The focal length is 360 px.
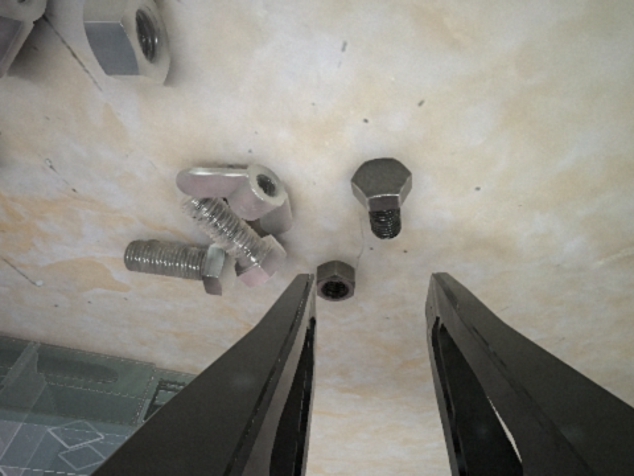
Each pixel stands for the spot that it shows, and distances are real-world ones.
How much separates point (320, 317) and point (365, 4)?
0.556ft

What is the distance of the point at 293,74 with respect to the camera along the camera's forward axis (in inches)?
5.07

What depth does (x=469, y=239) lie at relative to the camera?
0.577 feet

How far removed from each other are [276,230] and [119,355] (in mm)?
179

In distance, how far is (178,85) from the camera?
5.32 inches

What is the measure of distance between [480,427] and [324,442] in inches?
13.45

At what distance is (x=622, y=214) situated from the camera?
0.520 feet

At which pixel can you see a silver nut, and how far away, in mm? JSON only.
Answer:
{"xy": [127, 48], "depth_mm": 105}

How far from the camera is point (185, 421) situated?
0.179 feet

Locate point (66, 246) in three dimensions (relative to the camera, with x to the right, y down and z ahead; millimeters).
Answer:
(-126, 4, 198)

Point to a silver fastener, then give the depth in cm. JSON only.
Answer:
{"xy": [242, 189], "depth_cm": 14.5}

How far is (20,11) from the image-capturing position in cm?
11.0

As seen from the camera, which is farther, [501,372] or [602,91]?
[602,91]

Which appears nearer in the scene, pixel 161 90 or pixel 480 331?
pixel 480 331

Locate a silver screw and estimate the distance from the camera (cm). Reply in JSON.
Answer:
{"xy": [140, 257], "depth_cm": 17.9}

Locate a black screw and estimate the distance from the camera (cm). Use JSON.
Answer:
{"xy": [383, 179], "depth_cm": 13.9}

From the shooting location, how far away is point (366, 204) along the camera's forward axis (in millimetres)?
140

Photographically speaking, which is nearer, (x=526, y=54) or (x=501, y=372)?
(x=501, y=372)

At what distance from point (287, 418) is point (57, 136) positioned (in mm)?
141

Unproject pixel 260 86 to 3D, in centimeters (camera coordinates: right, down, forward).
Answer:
(-1.9, -5.4, 13.3)

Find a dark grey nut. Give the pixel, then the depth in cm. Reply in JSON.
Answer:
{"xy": [340, 288], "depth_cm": 20.0}

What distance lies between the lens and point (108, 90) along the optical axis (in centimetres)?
13.9
